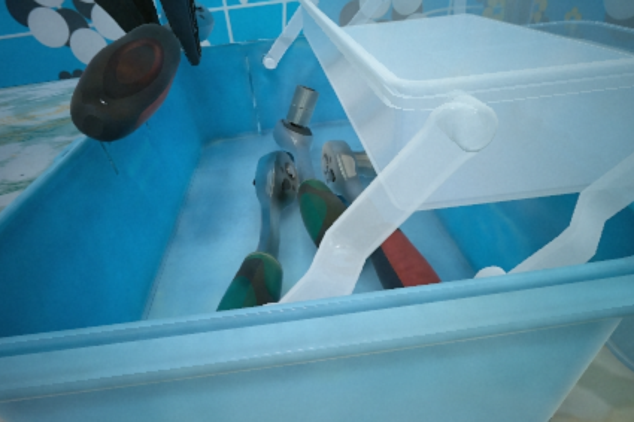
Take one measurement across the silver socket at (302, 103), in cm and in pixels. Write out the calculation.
Physical span ≈ 2.5 cm
Endpoints: (296, 124), (308, 88)
Apparent span = sqrt((308 - 296)^2 + (124 - 88)^2) = 38 px
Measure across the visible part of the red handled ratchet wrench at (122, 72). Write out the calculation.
Physical span ≈ 2.7 cm
Endpoints: (104, 46), (152, 114)
Apparent span = sqrt((152 - 104)^2 + (114 - 46)^2) = 83 px
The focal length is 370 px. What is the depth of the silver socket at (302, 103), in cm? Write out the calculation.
Distance from the camera = focal length * physical span / apparent span = 370 * 2.5 / 38 = 24.3 cm
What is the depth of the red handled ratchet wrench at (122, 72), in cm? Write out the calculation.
Distance from the camera = focal length * physical span / apparent span = 370 * 2.7 / 83 = 12.0 cm
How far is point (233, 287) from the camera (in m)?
0.13
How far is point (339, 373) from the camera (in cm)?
7.2
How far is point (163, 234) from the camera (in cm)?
18.9
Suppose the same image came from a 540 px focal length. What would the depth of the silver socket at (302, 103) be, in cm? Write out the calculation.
Distance from the camera = focal length * physical span / apparent span = 540 * 2.5 / 38 = 35.5 cm
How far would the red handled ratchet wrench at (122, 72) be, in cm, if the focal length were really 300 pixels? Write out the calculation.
Distance from the camera = focal length * physical span / apparent span = 300 * 2.7 / 83 = 9.8 cm
